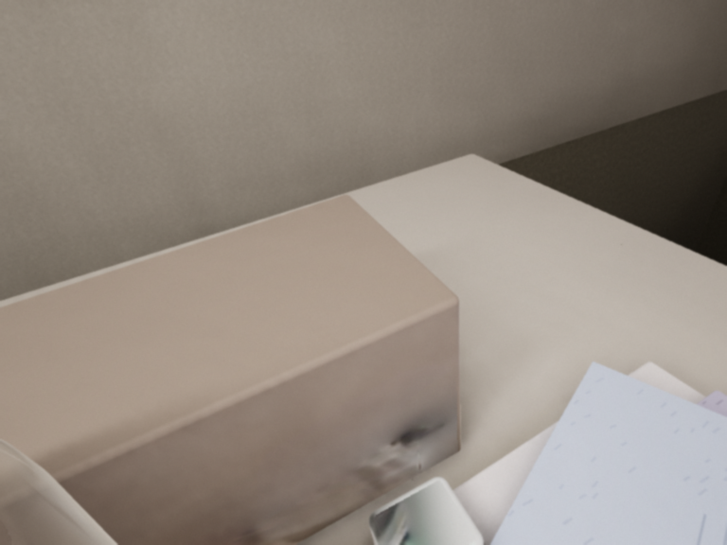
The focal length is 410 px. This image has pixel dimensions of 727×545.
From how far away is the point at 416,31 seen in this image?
51.0cm

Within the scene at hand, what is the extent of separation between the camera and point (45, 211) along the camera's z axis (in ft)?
1.446

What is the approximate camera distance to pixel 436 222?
0.313m

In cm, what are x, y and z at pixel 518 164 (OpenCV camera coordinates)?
(16.9, -11.8, 44.7)

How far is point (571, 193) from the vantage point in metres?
0.508

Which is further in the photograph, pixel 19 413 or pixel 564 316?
pixel 564 316

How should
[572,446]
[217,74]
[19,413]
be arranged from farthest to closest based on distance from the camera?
[217,74]
[572,446]
[19,413]

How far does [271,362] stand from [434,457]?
3.37 inches

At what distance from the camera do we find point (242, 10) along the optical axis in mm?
425

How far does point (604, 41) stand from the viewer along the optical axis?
0.638m

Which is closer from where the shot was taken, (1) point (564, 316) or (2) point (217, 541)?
(2) point (217, 541)

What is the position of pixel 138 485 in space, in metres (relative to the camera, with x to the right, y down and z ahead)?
(-0.056, 0.053, 0.102)

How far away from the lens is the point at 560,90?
65.0 cm

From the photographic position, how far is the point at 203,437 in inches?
4.09

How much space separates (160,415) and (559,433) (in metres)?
0.122

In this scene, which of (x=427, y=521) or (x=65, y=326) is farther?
(x=65, y=326)

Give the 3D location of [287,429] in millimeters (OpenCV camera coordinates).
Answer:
(-21, 44, 116)

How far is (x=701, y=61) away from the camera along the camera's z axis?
0.754 meters

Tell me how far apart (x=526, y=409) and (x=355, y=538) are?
8.7 cm

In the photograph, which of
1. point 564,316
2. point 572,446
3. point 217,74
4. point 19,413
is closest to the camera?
point 19,413

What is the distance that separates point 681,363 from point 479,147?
1.682ft

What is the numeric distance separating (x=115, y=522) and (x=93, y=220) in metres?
0.451

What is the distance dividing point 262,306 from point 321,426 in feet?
0.135
